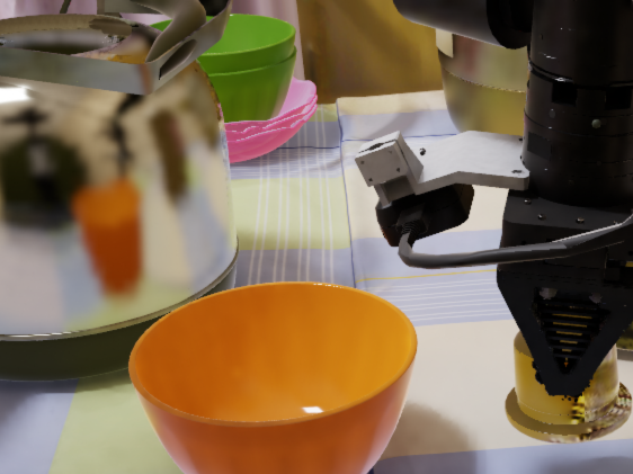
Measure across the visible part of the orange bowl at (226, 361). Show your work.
True size ≈ 14.4 cm
Edges: (133, 383), (410, 383)
Size in the image = 410 − 133 = 277 px
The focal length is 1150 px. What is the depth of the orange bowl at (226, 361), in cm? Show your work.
Distance = focal length × true size / size in the image = 1150 × 14.4 / 277 = 59.8 cm
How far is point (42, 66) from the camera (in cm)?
64.9
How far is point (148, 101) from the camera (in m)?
0.689
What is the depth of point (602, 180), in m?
0.495
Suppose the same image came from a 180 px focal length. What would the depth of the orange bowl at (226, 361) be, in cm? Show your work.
Distance = focal length × true size / size in the image = 180 × 14.4 / 277 = 9.4 cm
